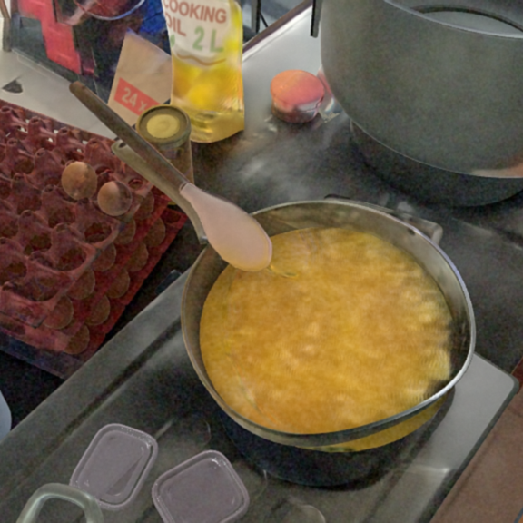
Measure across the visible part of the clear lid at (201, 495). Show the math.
Real span: about 8.3 cm
Opposite edges: (161, 518), (238, 475)
Span in pixels = sqrt((238 - 161)^2 + (518 - 475)^2) = 88 px
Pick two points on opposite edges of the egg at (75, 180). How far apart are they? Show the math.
Real span: about 4.2 cm
Opposite edges: (61, 180), (96, 180)
Span in pixels = 96 - 61 = 35 px
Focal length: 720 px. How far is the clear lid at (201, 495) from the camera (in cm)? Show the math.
Distance from the camera = focal length * real span / span in pixels = 720 * 8.3 / 88 = 67.9 cm
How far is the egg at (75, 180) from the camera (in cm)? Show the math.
Distance from the camera = focal length * real span / span in pixels = 720 * 4.2 / 35 = 86.4 cm
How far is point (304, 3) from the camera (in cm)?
139.5
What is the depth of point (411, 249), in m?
0.79
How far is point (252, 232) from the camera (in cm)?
77.1
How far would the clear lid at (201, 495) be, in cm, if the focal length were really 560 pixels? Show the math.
Distance from the camera = focal length * real span / span in pixels = 560 * 8.3 / 88 = 52.8 cm
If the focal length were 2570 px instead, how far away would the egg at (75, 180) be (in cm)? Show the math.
Distance from the camera = focal length * real span / span in pixels = 2570 * 4.2 / 35 = 308.4 cm
